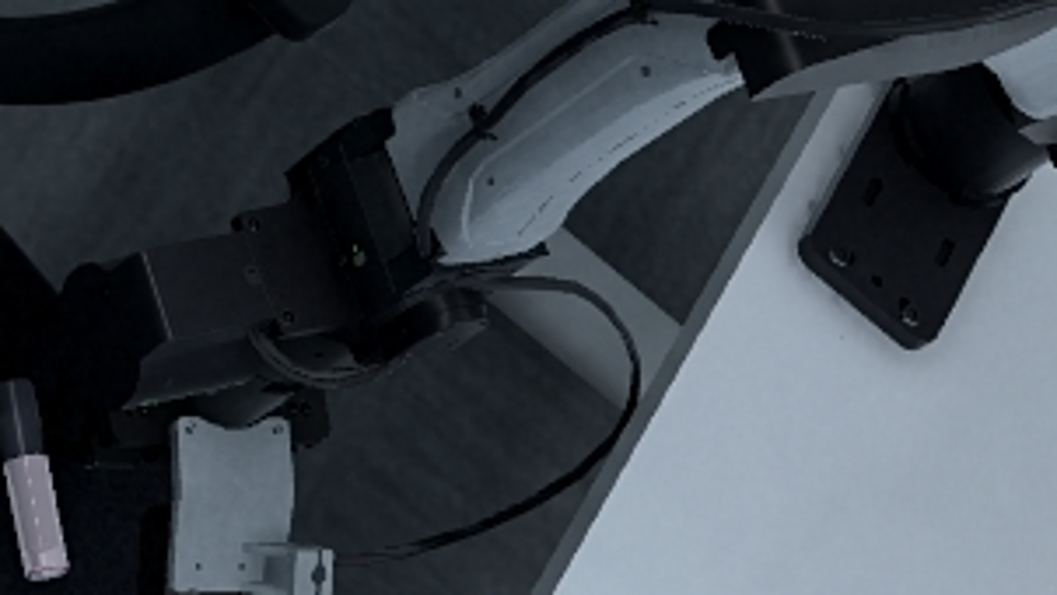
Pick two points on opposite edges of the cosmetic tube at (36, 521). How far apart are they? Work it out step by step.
True size ≈ 5.6 cm
Edges: (24, 455), (48, 579)
Size in pixels = √((48 − 24)² + (579 − 455)²) = 126 px
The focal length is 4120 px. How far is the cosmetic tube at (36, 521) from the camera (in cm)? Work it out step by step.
Distance from the camera = focal length × true size / size in pixels = 4120 × 5.6 / 126 = 183.1 cm
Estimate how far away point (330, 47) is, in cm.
260.9
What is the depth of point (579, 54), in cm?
140.4
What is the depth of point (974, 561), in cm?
167.0
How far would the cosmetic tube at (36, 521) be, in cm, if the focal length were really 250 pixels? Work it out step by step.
Distance from the camera = focal length × true size / size in pixels = 250 × 5.6 / 126 = 11.1 cm
